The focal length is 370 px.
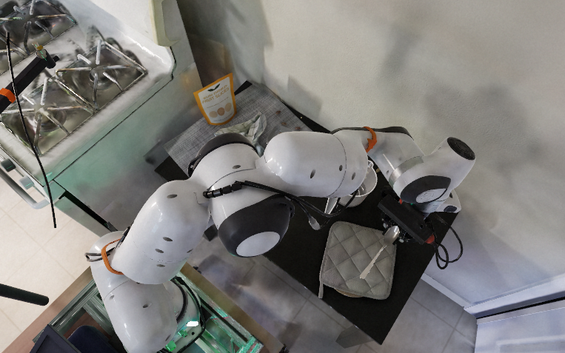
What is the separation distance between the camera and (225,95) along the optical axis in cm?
128.2

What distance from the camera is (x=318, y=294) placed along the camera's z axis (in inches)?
42.27

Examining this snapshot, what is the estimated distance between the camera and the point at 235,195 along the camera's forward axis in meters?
0.545

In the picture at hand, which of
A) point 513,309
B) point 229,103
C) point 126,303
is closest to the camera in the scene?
point 126,303

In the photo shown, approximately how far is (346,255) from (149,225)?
702mm

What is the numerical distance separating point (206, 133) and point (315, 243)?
0.558 metres

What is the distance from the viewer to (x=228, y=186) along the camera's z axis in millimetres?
544

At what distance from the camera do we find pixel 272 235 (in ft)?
1.776

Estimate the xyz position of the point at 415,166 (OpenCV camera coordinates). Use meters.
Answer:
(0.268, -0.020, 0.749)

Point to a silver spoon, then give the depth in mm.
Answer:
[389,240], 1027 mm

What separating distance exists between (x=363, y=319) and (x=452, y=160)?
0.544 m

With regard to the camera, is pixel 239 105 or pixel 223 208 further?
pixel 239 105

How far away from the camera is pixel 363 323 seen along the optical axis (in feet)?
3.433

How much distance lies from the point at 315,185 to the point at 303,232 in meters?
0.613

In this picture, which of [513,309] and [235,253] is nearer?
[235,253]

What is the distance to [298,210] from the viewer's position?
1.203 metres

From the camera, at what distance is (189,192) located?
567 mm

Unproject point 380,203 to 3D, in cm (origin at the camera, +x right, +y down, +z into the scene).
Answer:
(23.0, 6.4, 86.3)
